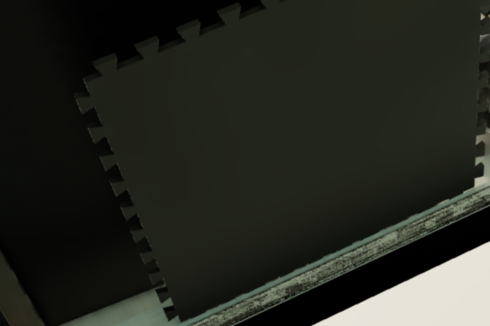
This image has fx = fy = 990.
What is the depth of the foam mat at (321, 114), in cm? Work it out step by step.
Real size: about 57.9 cm
Edge pixels: (129, 195), (488, 46)
Size in pixels = sqrt((488 - 129)^2 + (195 - 46)^2) = 389 px
Depth = focal length * real size / size in pixels = 990 * 57.9 / 389 = 147.4 cm
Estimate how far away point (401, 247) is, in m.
1.704
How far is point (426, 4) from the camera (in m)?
1.369
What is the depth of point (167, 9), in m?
1.343
